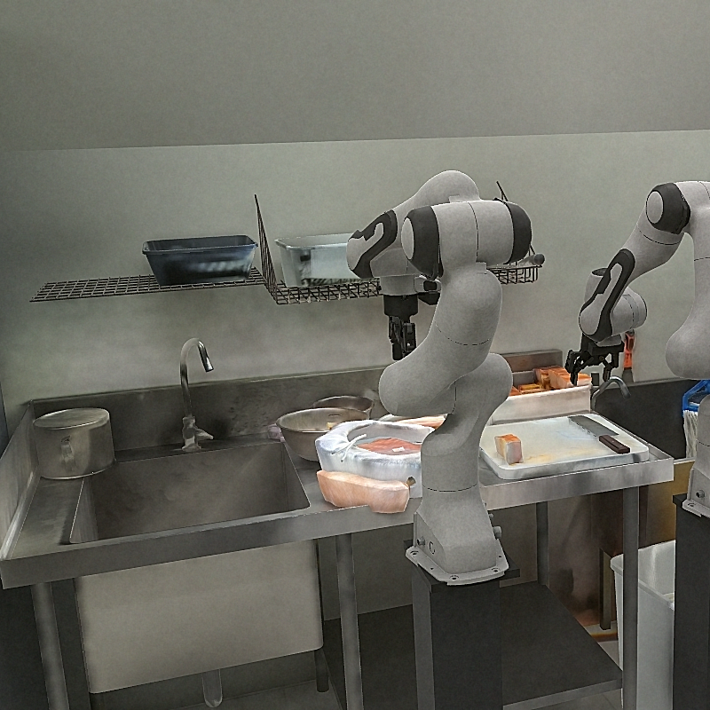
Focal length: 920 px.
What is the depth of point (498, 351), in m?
2.82
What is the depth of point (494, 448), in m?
2.32
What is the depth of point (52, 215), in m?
2.34
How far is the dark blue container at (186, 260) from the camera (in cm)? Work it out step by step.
Physical size ≈ 24.1 cm
Edges: (149, 263), (253, 257)
Size in pixels = √((253 − 149)² + (263 − 257)²) = 104 px
Depth = focal length × physical size / size in pixels = 920 × 24.1 / 104 = 213.2 cm
